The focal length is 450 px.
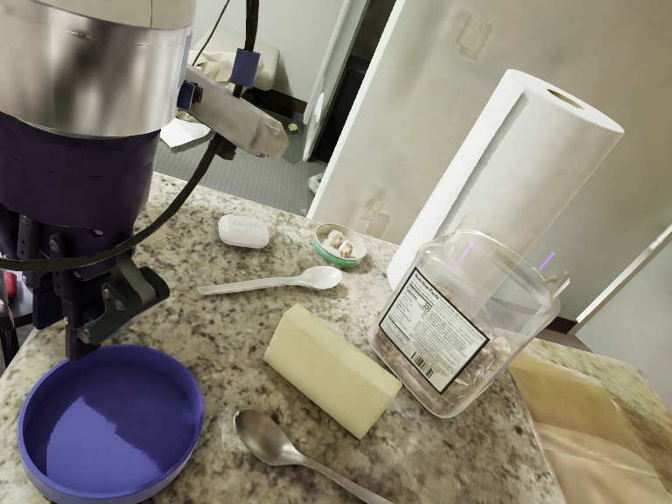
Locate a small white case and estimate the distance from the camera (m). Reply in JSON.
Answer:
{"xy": [234, 224], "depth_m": 0.526}

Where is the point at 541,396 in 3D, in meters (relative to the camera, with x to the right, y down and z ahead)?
(0.311, 0.220, 0.679)

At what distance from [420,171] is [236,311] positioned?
1.574 m

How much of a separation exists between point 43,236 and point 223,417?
195 mm

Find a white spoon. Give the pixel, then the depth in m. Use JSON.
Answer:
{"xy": [315, 279], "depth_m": 0.535}

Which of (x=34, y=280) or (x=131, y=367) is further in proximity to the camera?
(x=131, y=367)

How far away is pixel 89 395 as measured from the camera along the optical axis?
0.334 m

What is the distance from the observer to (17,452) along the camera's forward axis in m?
0.292

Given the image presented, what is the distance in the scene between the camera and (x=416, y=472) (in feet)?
1.279

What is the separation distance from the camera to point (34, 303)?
0.291m

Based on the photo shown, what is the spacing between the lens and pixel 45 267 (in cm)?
21.3

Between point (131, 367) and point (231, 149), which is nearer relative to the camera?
point (231, 149)

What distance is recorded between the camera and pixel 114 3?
0.155 m

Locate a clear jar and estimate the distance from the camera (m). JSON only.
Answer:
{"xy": [486, 302], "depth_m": 0.377}

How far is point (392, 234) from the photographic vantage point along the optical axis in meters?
2.100

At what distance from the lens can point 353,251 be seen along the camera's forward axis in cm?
61.3

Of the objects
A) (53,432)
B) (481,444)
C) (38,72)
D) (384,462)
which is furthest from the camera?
(481,444)

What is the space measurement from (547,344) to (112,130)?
0.831m

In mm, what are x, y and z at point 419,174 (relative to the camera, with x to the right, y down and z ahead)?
(357, -331, 1912)

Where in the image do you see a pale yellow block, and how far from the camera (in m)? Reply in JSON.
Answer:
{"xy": [321, 372], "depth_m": 0.385}

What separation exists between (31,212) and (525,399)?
0.662m
